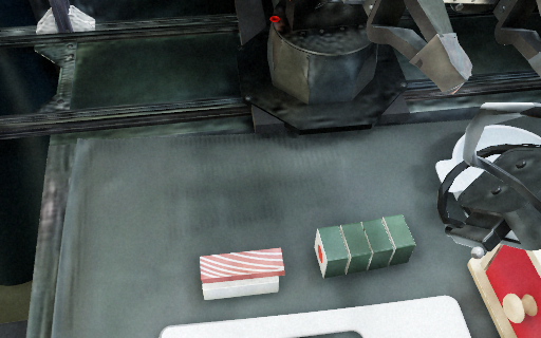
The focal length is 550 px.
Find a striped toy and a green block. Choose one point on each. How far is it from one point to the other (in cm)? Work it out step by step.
Striped toy: pixel (228, 266), depth ≈ 50.9 cm
Green block: pixel (357, 264), depth ≈ 53.0 cm
Gap in the image plane ≈ 12.2 cm
Depth gap = 53.0 − 50.9 = 2.1 cm
Total distance = √(gap in the image plane² + depth gap²) = √(12.2² + 2.1²) = 12.4 cm
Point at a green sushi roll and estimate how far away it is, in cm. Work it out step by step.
Position in the image: (375, 231)
Edge pixels: (375, 218), (381, 268)
Apparent size = √((381 − 375)² + (268 − 218)²) = 50 px
Physical size ≈ 4.9 cm
Depth = focal length × physical size / apparent size = 550 × 4.9 / 50 = 53.9 cm
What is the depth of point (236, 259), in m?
0.514
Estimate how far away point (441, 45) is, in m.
0.310
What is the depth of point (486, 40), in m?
0.783
